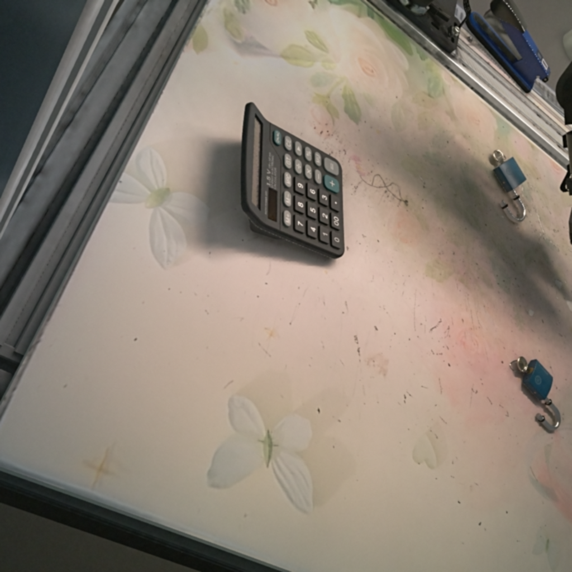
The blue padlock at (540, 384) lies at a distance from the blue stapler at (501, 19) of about 0.556 metres.
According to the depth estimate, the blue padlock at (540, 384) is 0.753 metres from the camera.
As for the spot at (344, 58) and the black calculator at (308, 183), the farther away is the spot at (344, 58).
